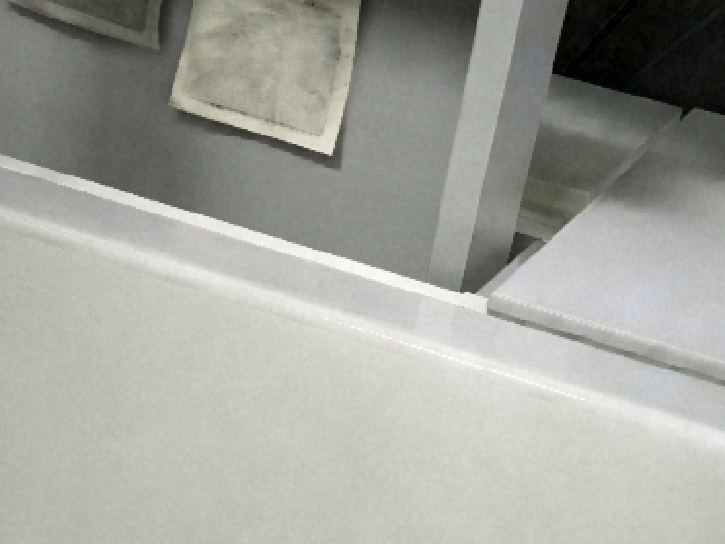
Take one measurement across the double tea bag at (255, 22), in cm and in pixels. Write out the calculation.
Actual size ≈ 7.3 cm
Edge pixels: (191, 12), (356, 40)
Apparent size = √((356 - 191)² + (40 - 12)²) = 167 px
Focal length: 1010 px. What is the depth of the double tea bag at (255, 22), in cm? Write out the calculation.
Depth = focal length × actual size / apparent size = 1010 × 7.3 / 167 = 44.1 cm
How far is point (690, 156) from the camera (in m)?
0.648
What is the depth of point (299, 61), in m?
0.417
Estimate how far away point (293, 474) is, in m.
0.263
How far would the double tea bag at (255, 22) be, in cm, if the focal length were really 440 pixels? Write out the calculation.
Depth = focal length × actual size / apparent size = 440 × 7.3 / 167 = 19.2 cm
